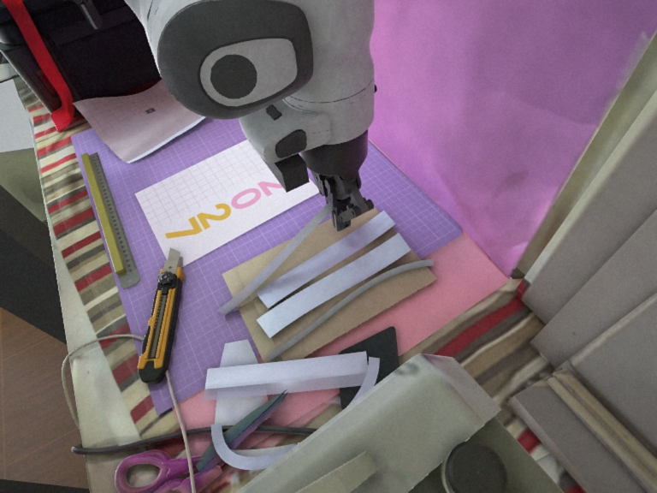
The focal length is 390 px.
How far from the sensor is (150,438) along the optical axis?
420mm

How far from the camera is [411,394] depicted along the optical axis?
20.1cm

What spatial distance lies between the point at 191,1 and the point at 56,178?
59.8 cm

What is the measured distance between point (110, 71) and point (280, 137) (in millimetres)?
629

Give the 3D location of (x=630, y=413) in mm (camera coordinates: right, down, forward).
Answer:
(280, 155, 362)

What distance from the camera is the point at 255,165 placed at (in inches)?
25.83

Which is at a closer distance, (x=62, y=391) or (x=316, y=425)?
(x=316, y=425)

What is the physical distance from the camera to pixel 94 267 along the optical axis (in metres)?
0.573

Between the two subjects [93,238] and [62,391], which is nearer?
[93,238]

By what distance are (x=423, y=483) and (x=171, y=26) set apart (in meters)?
0.313

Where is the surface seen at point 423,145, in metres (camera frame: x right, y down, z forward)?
(0.130, -0.138, 0.532)

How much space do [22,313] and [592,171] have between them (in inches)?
44.13

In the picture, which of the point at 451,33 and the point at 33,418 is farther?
the point at 33,418

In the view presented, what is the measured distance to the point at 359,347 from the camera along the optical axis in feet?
1.508

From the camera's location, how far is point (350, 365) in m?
0.429

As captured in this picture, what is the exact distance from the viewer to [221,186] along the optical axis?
636mm

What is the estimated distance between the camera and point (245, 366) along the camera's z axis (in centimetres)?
45.3
